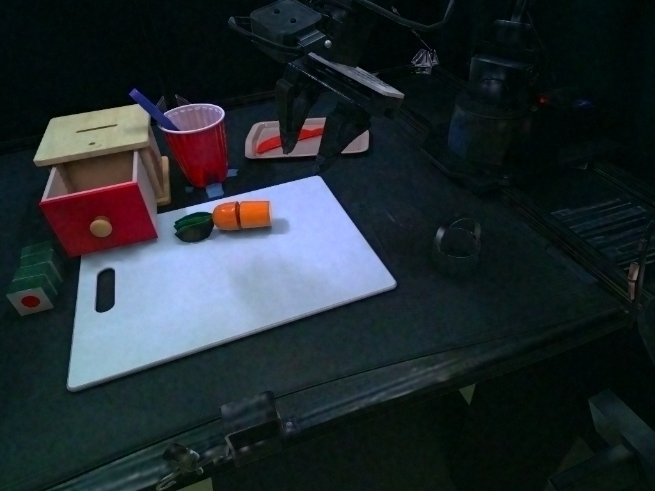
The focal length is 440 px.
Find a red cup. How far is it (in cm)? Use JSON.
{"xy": [199, 162], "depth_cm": 67.5}
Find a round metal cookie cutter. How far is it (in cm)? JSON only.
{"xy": [439, 259], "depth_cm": 52.8}
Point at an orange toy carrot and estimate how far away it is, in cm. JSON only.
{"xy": [200, 223], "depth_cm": 59.6}
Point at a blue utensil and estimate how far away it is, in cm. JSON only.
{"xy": [137, 98], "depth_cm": 62.0}
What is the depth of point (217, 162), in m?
0.69
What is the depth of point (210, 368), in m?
0.45
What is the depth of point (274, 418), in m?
0.35
